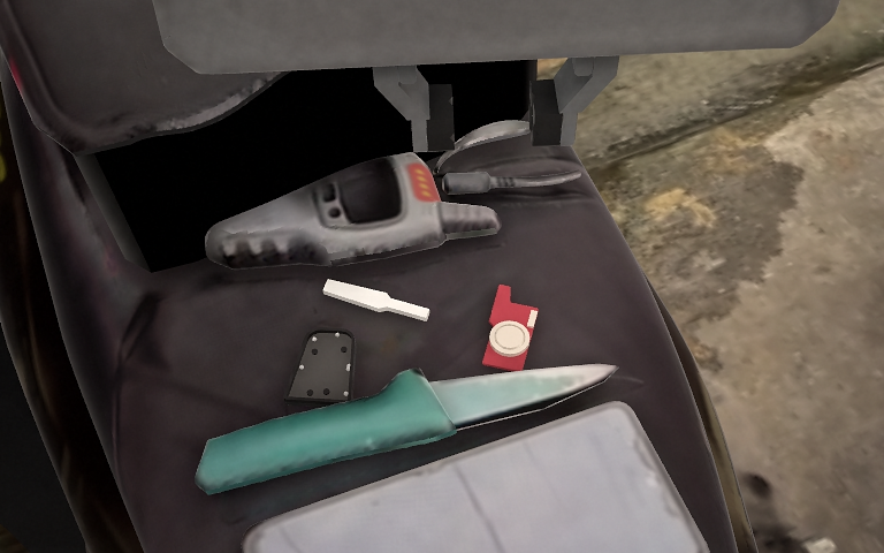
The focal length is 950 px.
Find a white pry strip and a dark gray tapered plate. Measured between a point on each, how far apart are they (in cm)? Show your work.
White pry strip: pixel (341, 290), depth ≈ 44.6 cm
Dark gray tapered plate: pixel (318, 351), depth ≈ 42.6 cm
Offset in the image plane ≈ 2.8 cm
Depth offset = 44.6 − 42.6 = 2.0 cm
Distance = √(offset in the image plane² + depth offset²) = √(2.8² + 2.0²) = 3.4 cm
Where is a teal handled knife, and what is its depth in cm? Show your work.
Position in the image: (289, 444)
Edges: (196, 471), (551, 367)
Size in the image = √((551 − 196)² + (471 − 367)²) = 370 px
Actual size ≈ 15.3 cm
Distance = focal length × actual size / size in the image = 950 × 15.3 / 370 = 39.3 cm
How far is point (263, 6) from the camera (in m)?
0.271
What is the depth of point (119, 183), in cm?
41.4
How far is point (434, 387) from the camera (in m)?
0.408
